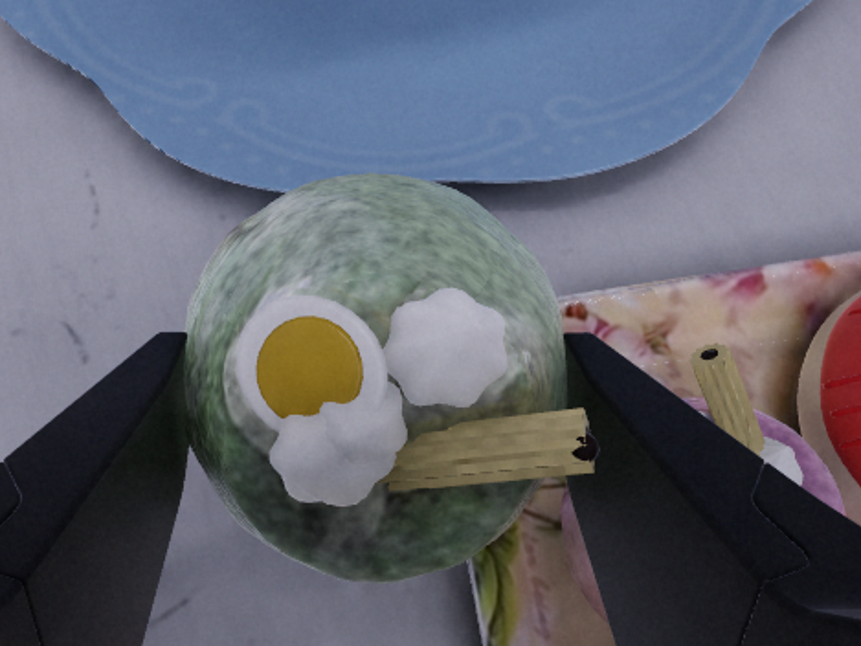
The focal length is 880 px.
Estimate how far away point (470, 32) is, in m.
0.25
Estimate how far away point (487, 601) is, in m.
0.17
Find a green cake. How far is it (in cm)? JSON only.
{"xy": [388, 340], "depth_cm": 9.3}
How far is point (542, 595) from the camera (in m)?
0.19
